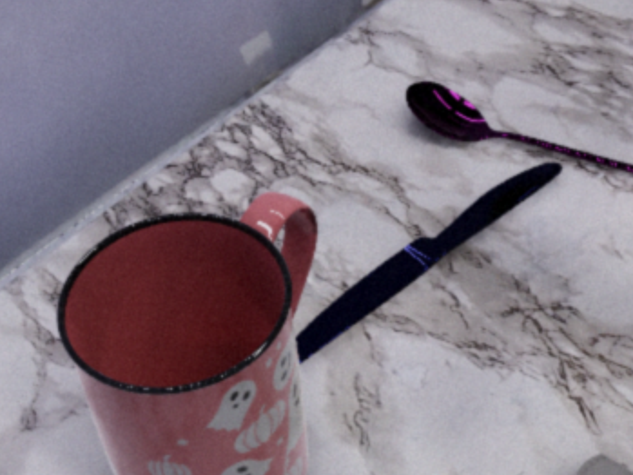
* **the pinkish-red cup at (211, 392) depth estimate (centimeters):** 31.7
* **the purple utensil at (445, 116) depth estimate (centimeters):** 58.7
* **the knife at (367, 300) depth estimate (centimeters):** 48.7
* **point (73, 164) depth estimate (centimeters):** 59.5
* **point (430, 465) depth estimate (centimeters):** 42.2
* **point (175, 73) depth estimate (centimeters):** 63.3
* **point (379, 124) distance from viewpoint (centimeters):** 59.5
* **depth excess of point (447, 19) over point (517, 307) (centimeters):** 19.1
